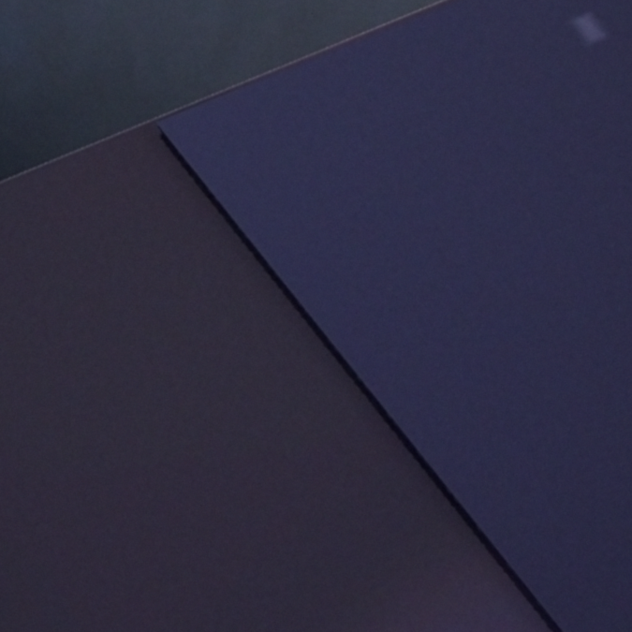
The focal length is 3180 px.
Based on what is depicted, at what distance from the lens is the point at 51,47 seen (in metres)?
1.28

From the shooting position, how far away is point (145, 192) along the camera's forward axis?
43.4 centimetres

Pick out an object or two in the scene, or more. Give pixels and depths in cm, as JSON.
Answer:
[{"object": "dark purple slab", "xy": [578, 258], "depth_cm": 38.7}]

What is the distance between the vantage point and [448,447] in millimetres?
373

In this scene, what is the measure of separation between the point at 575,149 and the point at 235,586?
7.3 cm

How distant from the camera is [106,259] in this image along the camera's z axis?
0.43 metres

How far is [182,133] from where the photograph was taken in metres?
0.44

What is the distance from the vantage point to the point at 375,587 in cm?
36.5

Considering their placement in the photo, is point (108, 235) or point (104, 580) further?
point (108, 235)

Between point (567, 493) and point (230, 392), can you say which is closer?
point (567, 493)

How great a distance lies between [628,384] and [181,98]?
3.155ft

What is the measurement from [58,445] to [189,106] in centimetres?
6.3

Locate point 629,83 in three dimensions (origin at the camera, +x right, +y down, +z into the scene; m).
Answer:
(0.040, -0.030, 0.407)

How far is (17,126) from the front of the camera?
1289 millimetres

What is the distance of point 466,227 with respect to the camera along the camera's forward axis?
15.73 inches

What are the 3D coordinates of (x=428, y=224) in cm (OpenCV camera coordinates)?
(1.4, -1.2, 40.3)

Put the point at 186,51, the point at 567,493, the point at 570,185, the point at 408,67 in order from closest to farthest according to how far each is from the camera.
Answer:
the point at 567,493, the point at 570,185, the point at 408,67, the point at 186,51

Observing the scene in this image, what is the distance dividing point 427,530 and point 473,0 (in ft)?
0.31
